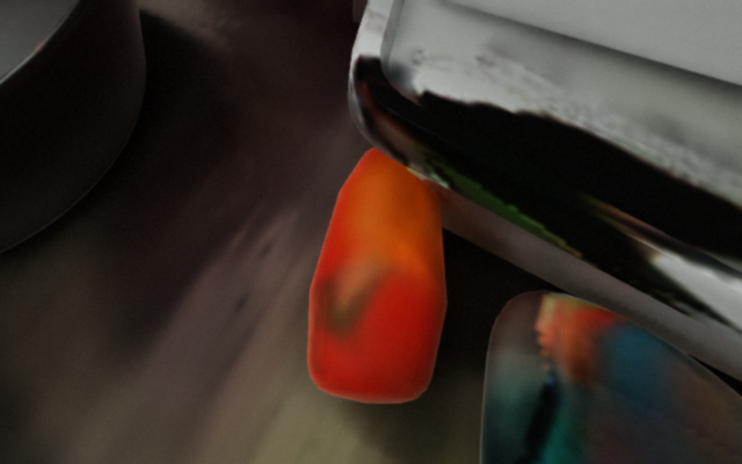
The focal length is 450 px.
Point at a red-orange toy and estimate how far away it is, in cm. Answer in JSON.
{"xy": [357, 342], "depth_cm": 10.1}
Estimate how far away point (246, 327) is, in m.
0.138
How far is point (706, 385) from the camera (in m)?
0.114
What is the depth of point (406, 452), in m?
0.126
